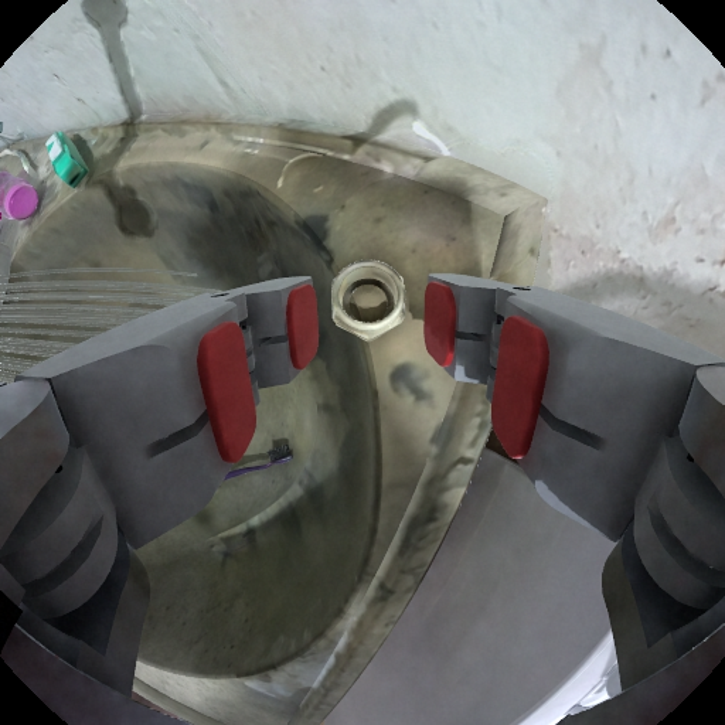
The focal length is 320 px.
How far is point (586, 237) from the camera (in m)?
0.188
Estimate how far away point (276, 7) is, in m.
0.084
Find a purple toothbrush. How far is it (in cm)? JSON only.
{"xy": [282, 451], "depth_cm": 37.1}
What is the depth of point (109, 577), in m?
0.031
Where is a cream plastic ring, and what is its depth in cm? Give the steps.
Pixel: (357, 273)
Edges: (368, 259), (368, 341)
Apparent size = 341 − 259 = 82 px
True size ≈ 4.3 cm
Distance from the camera = focal length × true size / apparent size = 320 × 4.3 / 82 = 16.8 cm
